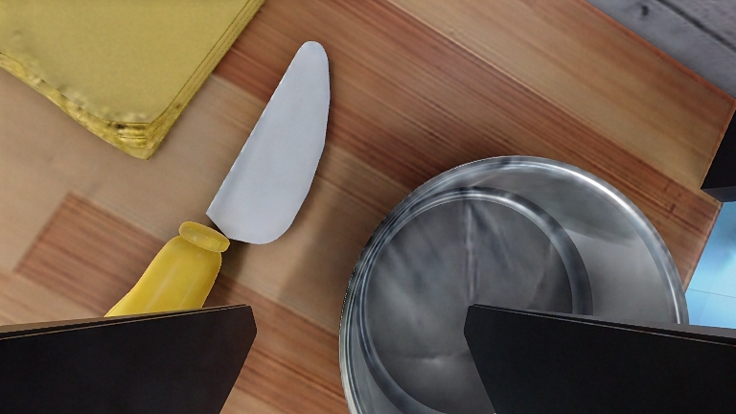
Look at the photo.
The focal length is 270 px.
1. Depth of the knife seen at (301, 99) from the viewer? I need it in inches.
It's 3.8 inches away.
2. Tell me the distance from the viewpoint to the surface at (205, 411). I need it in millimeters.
The camera is 59 millimeters from the surface at (205, 411).
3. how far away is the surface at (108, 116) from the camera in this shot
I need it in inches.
3.5 inches from the camera.
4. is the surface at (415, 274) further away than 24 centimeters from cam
nope
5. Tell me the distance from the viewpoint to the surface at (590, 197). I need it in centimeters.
Roughly 8.2 centimeters.
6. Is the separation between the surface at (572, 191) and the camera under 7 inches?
yep
